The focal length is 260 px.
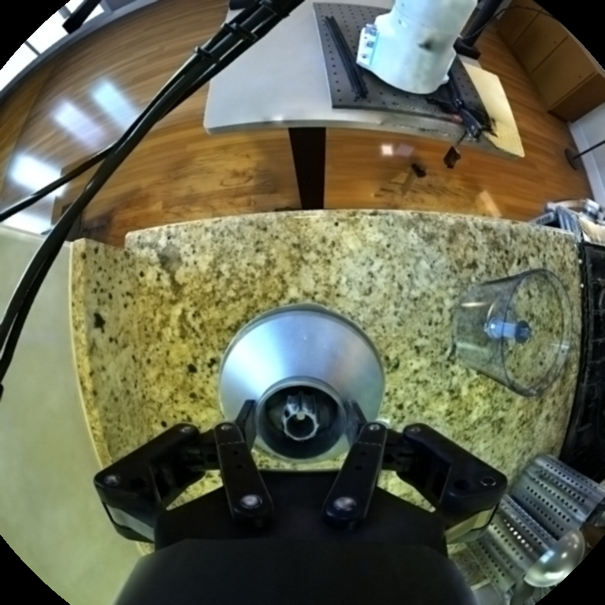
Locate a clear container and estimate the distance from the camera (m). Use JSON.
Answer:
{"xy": [502, 299], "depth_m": 0.200}

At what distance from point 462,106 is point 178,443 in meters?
0.598

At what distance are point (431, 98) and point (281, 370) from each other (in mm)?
516

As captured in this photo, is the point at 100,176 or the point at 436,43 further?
the point at 436,43

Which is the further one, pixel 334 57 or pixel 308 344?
pixel 334 57

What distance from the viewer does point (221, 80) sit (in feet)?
1.188

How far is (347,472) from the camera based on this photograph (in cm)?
7.0

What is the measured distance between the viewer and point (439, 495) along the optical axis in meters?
0.075

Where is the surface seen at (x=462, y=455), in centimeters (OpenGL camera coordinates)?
(6.0, -5.8, -7.4)

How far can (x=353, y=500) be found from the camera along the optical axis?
5.7cm

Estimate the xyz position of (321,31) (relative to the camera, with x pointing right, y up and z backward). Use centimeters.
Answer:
(4.0, 58.0, -34.7)

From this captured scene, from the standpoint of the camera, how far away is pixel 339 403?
0.467 feet

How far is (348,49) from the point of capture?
1.074ft

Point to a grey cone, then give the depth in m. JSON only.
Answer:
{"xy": [317, 342], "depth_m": 0.172}

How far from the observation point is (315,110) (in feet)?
1.186

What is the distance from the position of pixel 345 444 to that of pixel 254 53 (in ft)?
2.175

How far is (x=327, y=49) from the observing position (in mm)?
347

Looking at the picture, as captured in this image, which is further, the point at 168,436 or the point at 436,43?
the point at 436,43

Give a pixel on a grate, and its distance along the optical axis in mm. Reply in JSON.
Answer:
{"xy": [588, 309], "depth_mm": 281}

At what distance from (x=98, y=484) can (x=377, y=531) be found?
0.086 m
